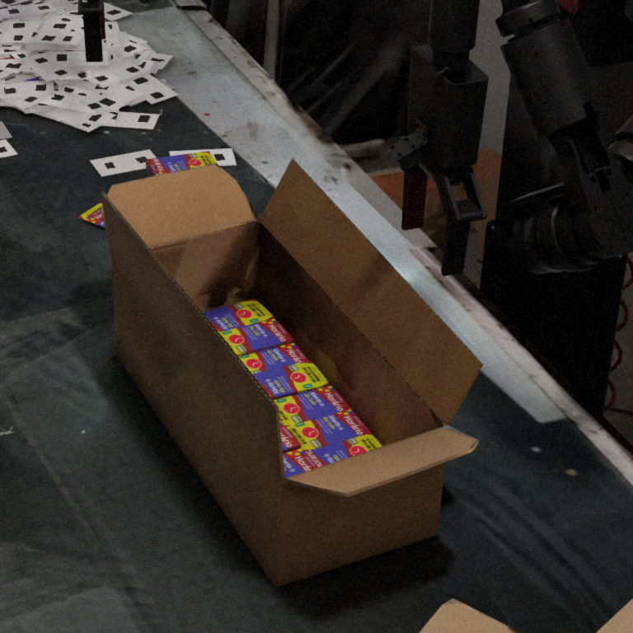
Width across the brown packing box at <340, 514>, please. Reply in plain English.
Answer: Somewhere near 0.31 meters.
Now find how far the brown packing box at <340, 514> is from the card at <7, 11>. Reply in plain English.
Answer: Around 1.41 meters.
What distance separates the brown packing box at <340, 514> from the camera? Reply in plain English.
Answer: 1.83 meters or so.
